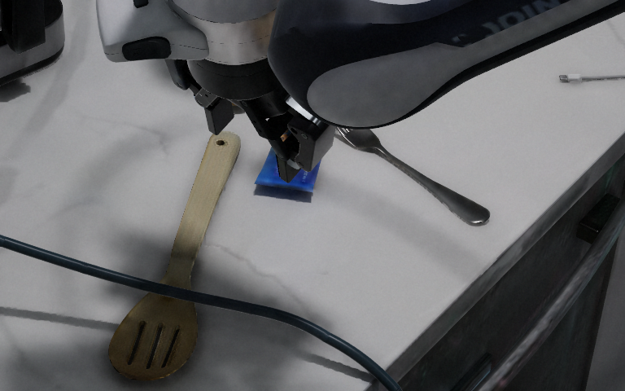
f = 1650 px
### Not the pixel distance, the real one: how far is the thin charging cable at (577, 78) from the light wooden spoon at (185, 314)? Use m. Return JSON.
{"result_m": 0.47}

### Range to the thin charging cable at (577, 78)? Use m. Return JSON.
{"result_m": 1.50}

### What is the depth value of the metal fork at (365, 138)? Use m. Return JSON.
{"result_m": 1.43}

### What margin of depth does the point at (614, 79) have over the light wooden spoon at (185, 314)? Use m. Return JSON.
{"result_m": 0.27}

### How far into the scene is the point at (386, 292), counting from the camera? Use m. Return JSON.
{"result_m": 1.29}

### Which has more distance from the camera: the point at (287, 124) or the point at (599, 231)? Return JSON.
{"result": "point at (599, 231)"}

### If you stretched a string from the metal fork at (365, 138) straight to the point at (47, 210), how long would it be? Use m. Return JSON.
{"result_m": 0.28}

